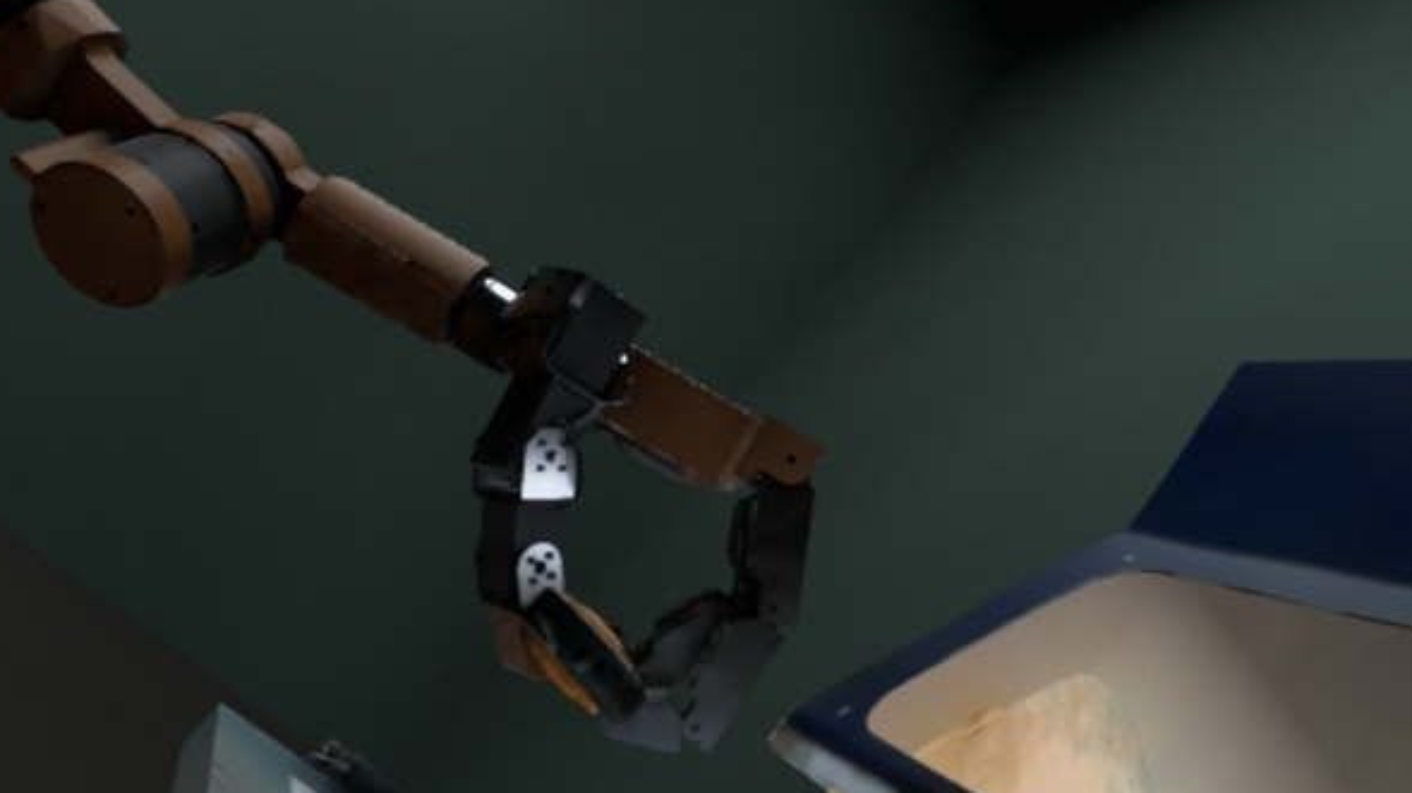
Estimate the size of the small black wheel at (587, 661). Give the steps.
True size ≈ 6.3 cm
Opposite edges: (529, 603), (637, 711)
Size in pixels = √((637 − 529)² + (711 − 603)²) = 153 px
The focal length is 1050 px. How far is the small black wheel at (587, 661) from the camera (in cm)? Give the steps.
Depth = focal length × true size / size in pixels = 1050 × 6.3 / 153 = 43.2 cm
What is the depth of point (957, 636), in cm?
44.2
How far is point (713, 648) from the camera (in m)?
0.476
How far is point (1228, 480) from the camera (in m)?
0.485
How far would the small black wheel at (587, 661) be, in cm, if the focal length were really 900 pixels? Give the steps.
Depth = focal length × true size / size in pixels = 900 × 6.3 / 153 = 37.1 cm
